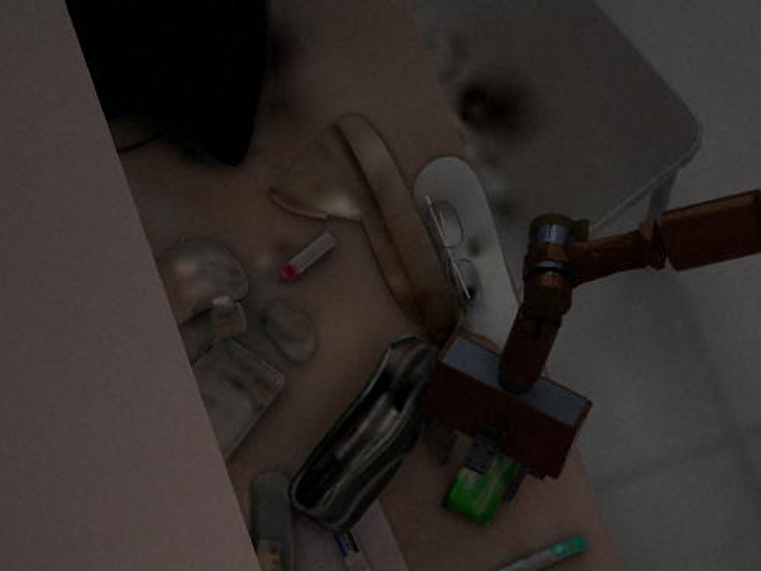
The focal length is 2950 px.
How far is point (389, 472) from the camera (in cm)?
296.3
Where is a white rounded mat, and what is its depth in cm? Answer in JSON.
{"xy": [456, 186], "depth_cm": 312.2}
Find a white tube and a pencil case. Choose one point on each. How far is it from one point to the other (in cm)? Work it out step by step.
White tube: pixel (287, 270), depth ~ 307.1 cm
Pencil case: pixel (388, 425), depth ~ 295.6 cm
Offset across the image ~ 19.4 cm
Depth offset = 307.1 - 295.6 = 11.5 cm
Total distance = sqrt(offset across the image**2 + depth offset**2) = sqrt(19.4**2 + 11.5**2) = 22.6 cm
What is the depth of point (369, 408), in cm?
297.4
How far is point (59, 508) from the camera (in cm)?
196.8
